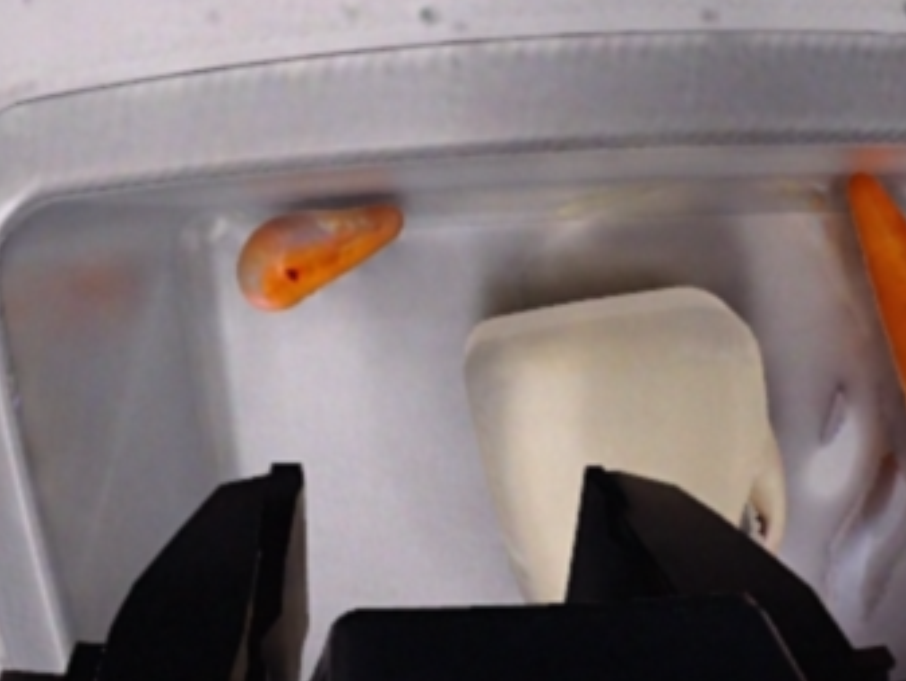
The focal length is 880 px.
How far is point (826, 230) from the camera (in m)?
0.170
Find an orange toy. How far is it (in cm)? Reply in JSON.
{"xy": [299, 267], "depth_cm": 17.6}
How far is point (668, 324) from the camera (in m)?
0.153
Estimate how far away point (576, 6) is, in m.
0.109
